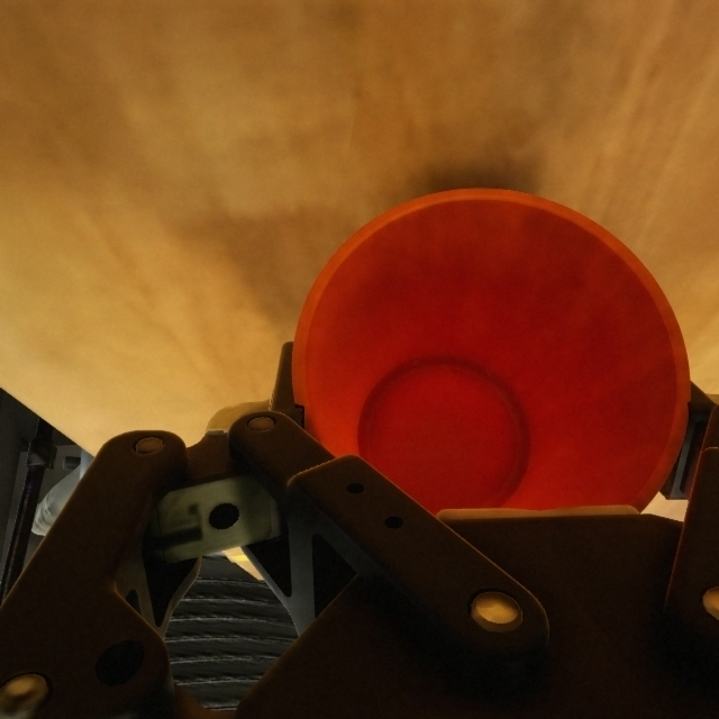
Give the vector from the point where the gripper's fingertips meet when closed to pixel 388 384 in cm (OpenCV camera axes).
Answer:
(-1.6, 0.8, 4.2)

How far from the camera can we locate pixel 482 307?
0.595ft

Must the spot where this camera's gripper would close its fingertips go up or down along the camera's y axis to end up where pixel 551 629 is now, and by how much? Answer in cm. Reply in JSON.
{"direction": "down", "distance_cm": 3.2}

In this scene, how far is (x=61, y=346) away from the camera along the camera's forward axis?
0.741 ft

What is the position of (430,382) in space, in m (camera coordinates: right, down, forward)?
(0.023, 0.007, 0.213)

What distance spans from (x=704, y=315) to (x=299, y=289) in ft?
0.47

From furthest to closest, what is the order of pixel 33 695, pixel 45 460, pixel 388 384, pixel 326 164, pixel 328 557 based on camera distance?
pixel 45 460, pixel 388 384, pixel 326 164, pixel 328 557, pixel 33 695

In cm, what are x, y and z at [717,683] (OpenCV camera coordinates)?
(3.8, 3.4, 7.0)

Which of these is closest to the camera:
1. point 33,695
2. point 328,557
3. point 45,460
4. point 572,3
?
point 33,695

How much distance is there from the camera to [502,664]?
67mm

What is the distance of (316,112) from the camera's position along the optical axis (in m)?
0.14

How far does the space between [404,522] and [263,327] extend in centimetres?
14.6

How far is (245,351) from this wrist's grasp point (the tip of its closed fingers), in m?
0.09

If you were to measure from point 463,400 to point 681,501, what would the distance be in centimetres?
33.5

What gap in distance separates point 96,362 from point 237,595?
793mm

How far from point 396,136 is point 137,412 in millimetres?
179

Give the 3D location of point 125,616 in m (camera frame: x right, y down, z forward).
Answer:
(-0.027, 0.030, 0.077)

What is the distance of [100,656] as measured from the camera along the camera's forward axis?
0.236ft

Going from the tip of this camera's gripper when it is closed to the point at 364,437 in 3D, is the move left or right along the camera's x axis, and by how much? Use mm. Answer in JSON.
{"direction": "left", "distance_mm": 23}

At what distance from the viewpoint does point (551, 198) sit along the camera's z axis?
172 mm

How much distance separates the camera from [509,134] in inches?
5.96

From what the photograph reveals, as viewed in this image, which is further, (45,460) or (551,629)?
(45,460)

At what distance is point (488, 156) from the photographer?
15.7cm

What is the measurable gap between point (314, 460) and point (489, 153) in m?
0.09

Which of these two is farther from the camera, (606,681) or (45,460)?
(45,460)

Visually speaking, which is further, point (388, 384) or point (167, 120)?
point (388, 384)

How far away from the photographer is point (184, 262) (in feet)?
0.61
